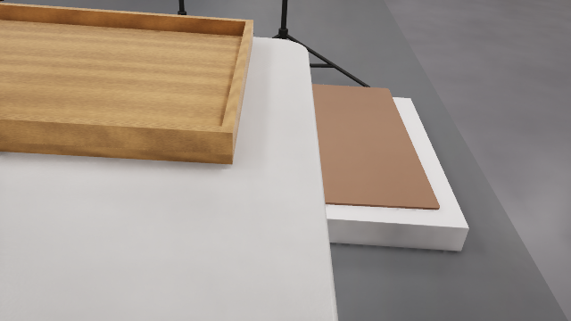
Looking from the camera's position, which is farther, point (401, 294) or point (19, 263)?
point (401, 294)

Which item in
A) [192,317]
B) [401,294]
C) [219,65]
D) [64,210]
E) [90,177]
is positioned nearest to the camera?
[192,317]

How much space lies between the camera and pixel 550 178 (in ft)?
5.825

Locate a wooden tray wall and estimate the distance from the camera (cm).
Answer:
(144, 140), 30.8 cm

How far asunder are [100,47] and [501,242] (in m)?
1.360

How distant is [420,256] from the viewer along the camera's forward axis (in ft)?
4.519

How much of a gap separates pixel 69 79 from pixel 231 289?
0.267 meters

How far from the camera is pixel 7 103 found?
1.155ft

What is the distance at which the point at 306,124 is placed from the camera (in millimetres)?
375

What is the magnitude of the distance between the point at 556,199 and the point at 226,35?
156.7 cm

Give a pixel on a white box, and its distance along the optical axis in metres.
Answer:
(398, 222), 1.353 metres

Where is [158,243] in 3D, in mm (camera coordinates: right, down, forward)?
(-68, 45, 249)

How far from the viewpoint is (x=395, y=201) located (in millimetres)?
1424

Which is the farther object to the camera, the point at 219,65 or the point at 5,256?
the point at 219,65

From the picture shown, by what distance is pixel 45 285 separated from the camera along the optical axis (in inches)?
8.66

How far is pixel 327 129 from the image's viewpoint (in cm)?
177.9

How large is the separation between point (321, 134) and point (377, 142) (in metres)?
0.211

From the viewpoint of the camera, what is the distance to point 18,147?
310 millimetres

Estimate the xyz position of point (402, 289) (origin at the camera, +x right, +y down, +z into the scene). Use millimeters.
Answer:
(320, 352, 1265)
